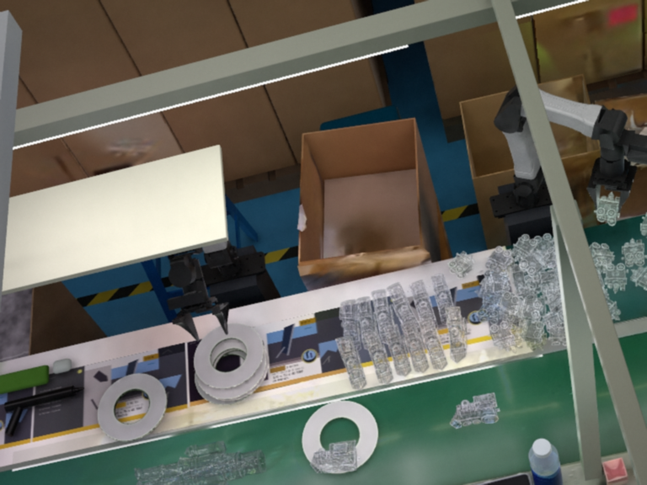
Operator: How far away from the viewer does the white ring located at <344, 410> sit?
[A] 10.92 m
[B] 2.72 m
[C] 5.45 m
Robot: [B]
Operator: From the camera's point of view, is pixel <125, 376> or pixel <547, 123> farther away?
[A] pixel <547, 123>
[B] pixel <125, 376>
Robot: [B]
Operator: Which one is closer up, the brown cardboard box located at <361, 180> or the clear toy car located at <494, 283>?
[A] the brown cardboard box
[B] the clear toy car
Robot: [B]
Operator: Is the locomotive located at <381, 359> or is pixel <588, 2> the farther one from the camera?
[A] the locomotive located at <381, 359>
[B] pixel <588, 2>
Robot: [B]
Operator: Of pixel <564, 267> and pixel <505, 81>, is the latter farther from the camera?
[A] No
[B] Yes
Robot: [B]
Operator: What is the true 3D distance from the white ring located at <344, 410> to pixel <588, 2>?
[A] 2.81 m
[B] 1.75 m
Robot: [B]
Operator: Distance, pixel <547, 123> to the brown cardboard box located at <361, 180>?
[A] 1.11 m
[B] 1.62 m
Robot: [B]
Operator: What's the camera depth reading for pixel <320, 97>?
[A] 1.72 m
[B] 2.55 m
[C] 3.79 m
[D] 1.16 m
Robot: [C]
